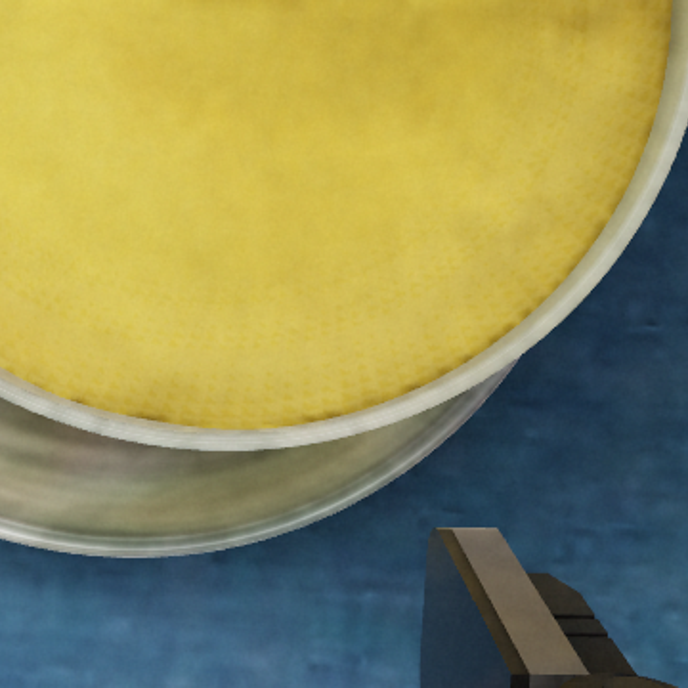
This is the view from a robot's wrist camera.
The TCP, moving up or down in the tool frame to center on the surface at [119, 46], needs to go 0.059 m up.
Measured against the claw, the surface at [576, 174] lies right.
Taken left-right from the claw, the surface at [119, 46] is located 0.002 m to the left.
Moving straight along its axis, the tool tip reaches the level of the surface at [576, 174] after 0.030 m.
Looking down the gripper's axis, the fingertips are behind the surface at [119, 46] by 0.040 m.
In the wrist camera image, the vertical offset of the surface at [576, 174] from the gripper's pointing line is 0.044 m up.
